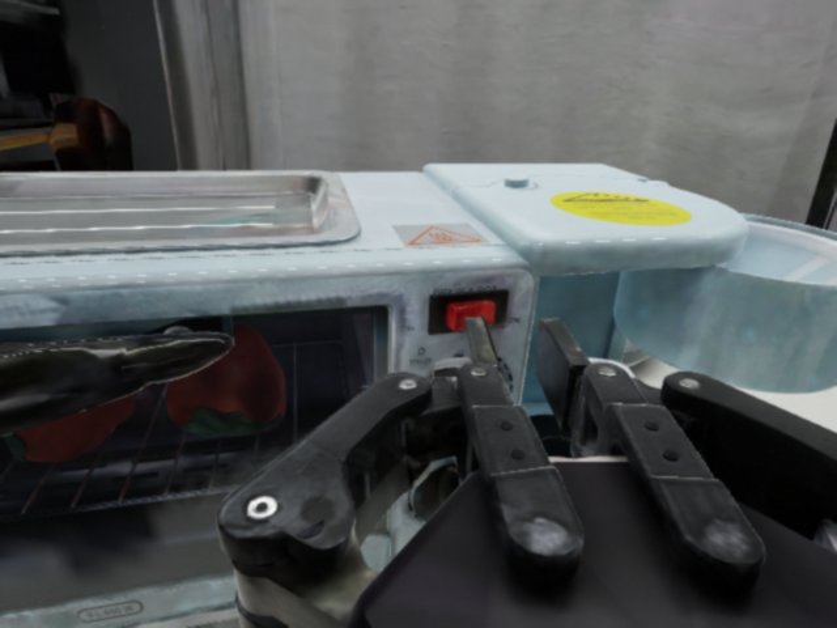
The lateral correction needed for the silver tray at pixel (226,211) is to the left.
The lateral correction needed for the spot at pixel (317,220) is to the left.
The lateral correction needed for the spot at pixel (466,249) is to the left.
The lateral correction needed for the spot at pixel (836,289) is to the right.
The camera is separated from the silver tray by 0.26 metres.
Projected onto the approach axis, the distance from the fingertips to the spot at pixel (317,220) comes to 0.10 metres.
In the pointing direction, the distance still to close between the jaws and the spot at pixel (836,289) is 0.03 metres.
